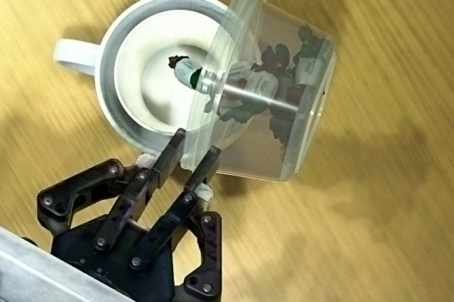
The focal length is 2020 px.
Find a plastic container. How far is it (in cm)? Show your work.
Pixel: (253, 54)
Edge pixels: (233, 175), (287, 13)
Size in the image = √((287 − 233)² + (175 − 13)²) = 171 px
Physical size ≈ 11.1 cm
Distance from the camera = focal length × physical size ÷ size in the image = 2020 × 11.1 ÷ 171 = 131.1 cm
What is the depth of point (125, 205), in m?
1.251
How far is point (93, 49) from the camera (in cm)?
143.9
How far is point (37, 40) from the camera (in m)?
1.520
